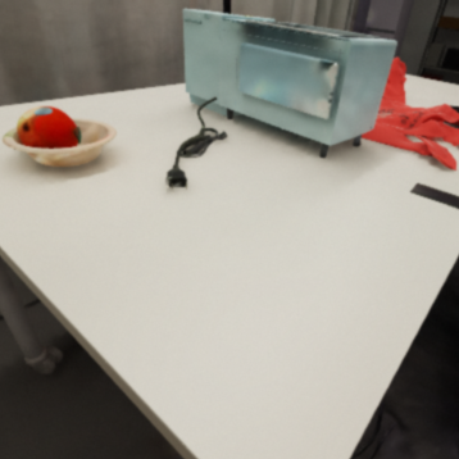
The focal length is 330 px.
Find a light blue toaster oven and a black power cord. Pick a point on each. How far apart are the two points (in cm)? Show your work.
Light blue toaster oven: at (322, 91), depth ≈ 58.1 cm
Black power cord: at (175, 177), depth ≈ 49.9 cm
Difference across the image ≈ 28.5 cm
Depth difference = 58.1 − 49.9 = 8.2 cm
Total distance = √(difference across the image² + depth difference²) = √(28.5² + 8.2²) = 29.7 cm
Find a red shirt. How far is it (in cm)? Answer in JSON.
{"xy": [430, 126], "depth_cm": 81.8}
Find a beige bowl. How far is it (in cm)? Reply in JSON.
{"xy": [55, 158], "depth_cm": 50.1}
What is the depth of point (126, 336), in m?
0.28
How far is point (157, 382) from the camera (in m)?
0.26
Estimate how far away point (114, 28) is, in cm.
102.5
